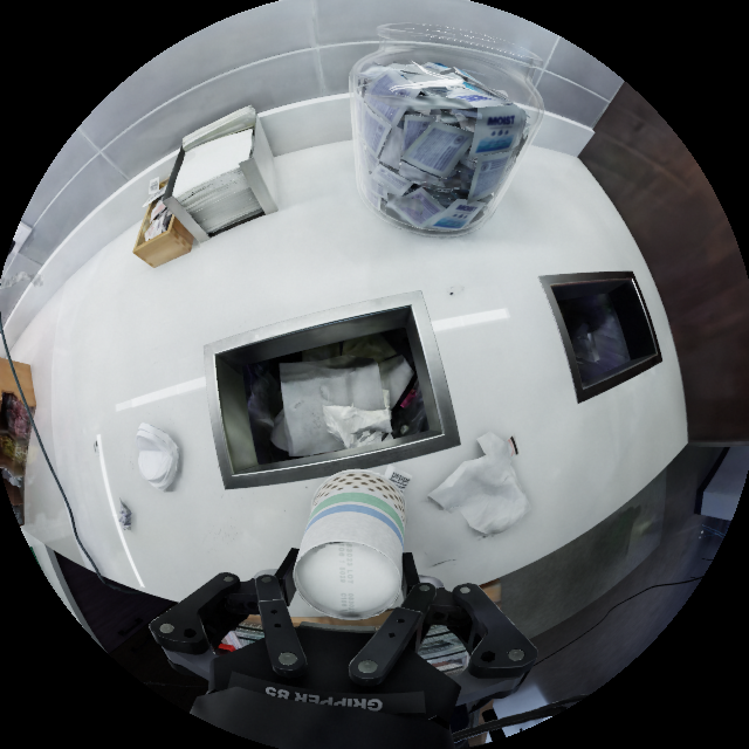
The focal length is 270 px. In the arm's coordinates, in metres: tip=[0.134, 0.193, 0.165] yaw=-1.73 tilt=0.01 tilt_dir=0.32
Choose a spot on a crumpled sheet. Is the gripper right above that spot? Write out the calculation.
Crumpled sheet: at (490, 485)
Where the gripper would land: (361, 500)
Offset right in the picture ≈ 0.147 m
Offset up in the picture ≈ 0.013 m
Picture right, in the arm's axes = (cos(yaw), sin(yaw)) = (cos(-1.73), sin(-1.73)) = (-0.159, -0.987)
Picture up, in the arm's axes = (-sin(yaw), cos(yaw)) = (0.987, -0.159)
Move = offset right · picture right + offset up · picture up = 0.147 · (-0.159, -0.987) + 0.013 · (0.987, -0.159) = (-0.011, -0.147) m
New position = tip + move = (0.134, 0.193) + (-0.011, -0.147) = (0.123, 0.046) m
Distance to move = √((-0.011)² + (-0.147)²) = 0.147 m
Lined up (within 0.02 m)? 0.147 ≥ 0.02, so no
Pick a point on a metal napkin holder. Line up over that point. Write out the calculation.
Metal napkin holder: at (259, 171)
Where the gripper would land: (361, 500)
Offset right in the picture ≈ -0.130 m
Offset up in the picture ≈ 0.389 m
Picture right, in the arm's axes = (cos(yaw), sin(yaw)) = (cos(-1.73), sin(-1.73)) = (-0.159, -0.987)
Picture up, in the arm's axes = (-sin(yaw), cos(yaw)) = (0.987, -0.159)
Move = offset right · picture right + offset up · picture up = -0.130 · (-0.159, -0.987) + 0.389 · (0.987, -0.159) = (0.405, 0.066) m
New position = tip + move = (0.134, 0.193) + (0.405, 0.066) = (0.539, 0.259) m
Distance to move = √(0.405² + 0.066²) = 0.410 m
Lined up before the move (within 0.02 m)? 0.410 ≥ 0.02, so no
